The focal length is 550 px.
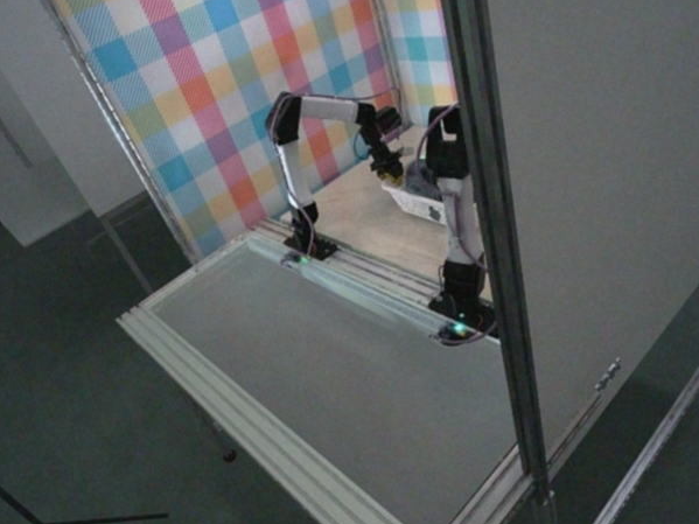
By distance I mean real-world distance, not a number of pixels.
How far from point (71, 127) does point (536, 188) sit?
7.251 feet

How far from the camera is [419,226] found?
160.5 cm

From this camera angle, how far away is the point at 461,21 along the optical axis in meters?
0.496

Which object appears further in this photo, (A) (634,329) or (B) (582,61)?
(A) (634,329)

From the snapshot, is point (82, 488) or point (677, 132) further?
point (82, 488)

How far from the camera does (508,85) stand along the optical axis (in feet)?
1.926

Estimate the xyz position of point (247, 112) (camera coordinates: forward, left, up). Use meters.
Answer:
(1.782, 0.328, 0.483)

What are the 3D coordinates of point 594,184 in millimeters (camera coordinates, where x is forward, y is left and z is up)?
(782, -350, 110)

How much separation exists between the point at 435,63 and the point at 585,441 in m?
1.378

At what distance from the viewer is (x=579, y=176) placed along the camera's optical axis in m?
0.746

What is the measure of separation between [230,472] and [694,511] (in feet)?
4.938

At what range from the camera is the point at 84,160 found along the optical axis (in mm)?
2391

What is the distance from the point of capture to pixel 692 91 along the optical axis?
92.2 centimetres

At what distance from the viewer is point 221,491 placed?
1990mm

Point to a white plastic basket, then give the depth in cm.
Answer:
[411, 197], 154.4 cm

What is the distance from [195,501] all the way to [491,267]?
1.742 meters

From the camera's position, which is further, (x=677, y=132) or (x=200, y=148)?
(x=200, y=148)

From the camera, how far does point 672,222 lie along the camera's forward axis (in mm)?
1036
